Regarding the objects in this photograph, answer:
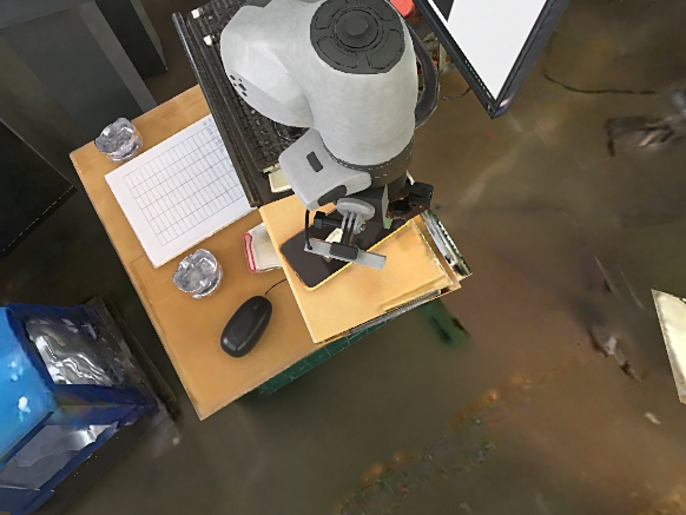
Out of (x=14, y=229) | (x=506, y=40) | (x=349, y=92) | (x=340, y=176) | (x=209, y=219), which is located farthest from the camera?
(x=14, y=229)

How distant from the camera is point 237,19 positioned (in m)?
0.484

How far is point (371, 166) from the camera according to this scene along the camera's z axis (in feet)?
1.746

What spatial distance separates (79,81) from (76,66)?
4.5 cm

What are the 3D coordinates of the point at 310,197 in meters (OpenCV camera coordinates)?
(-0.030, -0.056, 0.552)

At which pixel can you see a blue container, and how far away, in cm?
[10,370], 111.4 cm

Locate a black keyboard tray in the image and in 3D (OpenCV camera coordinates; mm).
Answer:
[259, 191], at (-122, -97, 858)

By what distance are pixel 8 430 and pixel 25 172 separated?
0.634 m

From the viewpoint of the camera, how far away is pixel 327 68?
0.422m

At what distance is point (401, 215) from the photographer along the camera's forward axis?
698 millimetres

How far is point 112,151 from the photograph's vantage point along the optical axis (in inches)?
43.16

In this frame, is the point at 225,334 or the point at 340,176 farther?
the point at 225,334

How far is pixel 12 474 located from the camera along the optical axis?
118.9 cm

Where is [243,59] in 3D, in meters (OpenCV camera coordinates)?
(-0.082, -0.162, 0.478)

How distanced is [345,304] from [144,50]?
51.53 inches

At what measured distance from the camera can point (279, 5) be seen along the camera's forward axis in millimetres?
467

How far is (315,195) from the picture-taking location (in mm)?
551

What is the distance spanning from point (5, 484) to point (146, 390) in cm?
37.9

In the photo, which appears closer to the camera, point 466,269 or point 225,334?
point 466,269

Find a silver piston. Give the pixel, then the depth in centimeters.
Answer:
[118,136], 110.5 centimeters
